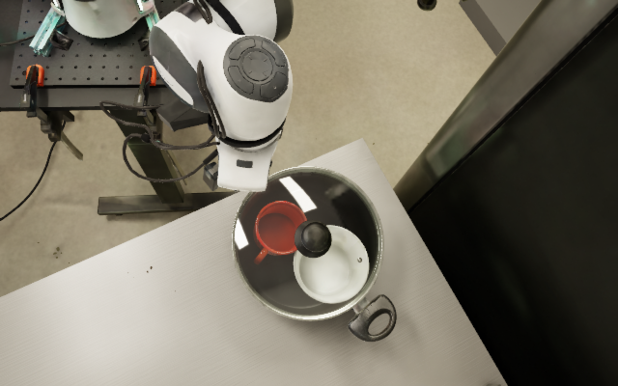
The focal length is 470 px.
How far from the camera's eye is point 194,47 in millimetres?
490

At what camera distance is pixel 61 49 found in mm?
890

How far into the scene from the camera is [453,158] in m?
0.849

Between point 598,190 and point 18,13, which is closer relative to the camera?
point 598,190

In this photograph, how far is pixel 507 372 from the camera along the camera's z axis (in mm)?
983

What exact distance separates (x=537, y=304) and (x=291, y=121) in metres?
1.386

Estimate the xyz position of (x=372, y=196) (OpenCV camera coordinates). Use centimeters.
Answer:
(12.4, 0.7, 91.2)

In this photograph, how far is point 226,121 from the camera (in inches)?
20.55

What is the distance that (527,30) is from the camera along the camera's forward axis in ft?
1.900

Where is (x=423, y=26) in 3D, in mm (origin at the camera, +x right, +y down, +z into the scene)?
(546, -795, 2225)

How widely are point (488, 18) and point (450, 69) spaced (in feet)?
0.959

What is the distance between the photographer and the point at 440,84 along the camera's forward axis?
6.976ft

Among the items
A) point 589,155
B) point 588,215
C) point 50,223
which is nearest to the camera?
point 589,155

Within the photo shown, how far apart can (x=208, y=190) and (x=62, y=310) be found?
42.85 inches

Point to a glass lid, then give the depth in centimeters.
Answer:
[281, 261], 71.1 centimeters

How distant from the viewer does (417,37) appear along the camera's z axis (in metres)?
2.201

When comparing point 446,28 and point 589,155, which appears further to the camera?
point 446,28

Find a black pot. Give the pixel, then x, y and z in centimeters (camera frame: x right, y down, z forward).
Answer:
[360, 331], at (8.1, 21.7, 73.0)

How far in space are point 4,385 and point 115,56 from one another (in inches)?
23.67
